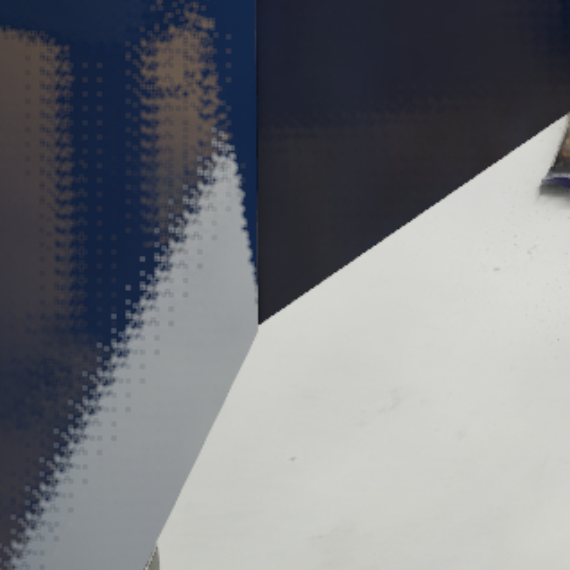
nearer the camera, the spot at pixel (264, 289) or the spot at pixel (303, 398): spot at pixel (264, 289)
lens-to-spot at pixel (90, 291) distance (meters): 1.64
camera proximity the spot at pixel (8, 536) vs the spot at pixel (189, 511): spot at pixel (8, 536)
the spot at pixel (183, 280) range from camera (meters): 1.81
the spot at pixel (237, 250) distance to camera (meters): 1.90
